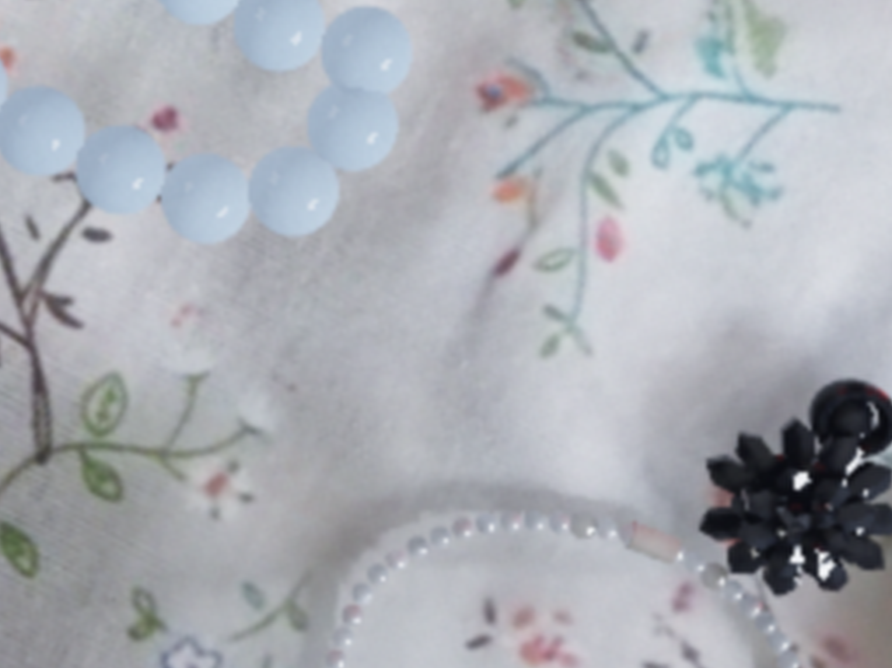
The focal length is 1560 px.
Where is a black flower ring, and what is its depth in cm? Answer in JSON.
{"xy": [778, 529], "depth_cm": 19.1}
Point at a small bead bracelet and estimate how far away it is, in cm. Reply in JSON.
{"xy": [673, 550], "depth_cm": 19.7}
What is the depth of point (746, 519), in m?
0.193
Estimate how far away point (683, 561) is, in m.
0.200
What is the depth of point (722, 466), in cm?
19.4
